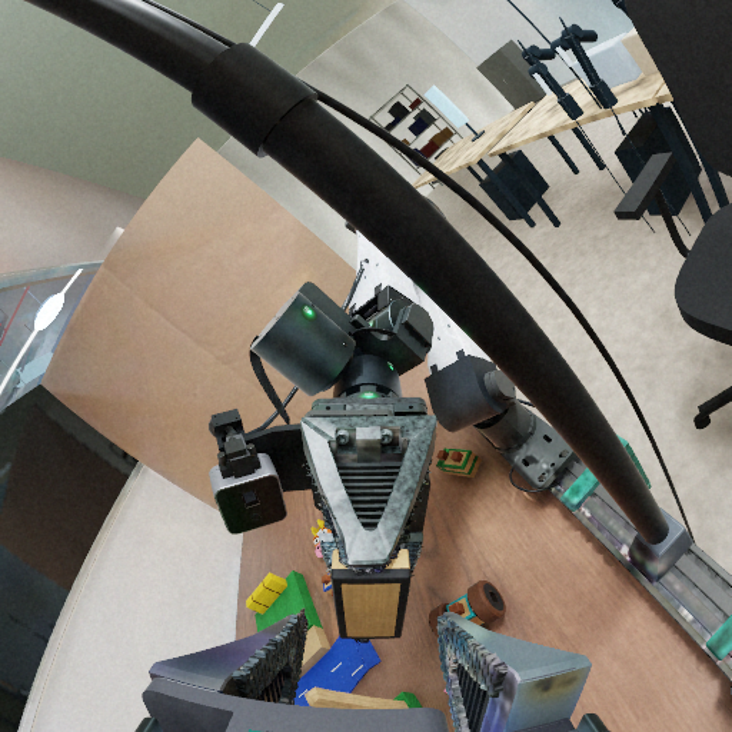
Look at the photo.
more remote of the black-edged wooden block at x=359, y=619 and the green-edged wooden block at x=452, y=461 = green-edged wooden block
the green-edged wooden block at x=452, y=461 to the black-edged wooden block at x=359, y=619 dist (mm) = 424
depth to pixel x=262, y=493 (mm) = 210
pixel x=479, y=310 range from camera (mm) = 129
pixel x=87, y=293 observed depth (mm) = 785
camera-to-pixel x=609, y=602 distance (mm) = 262
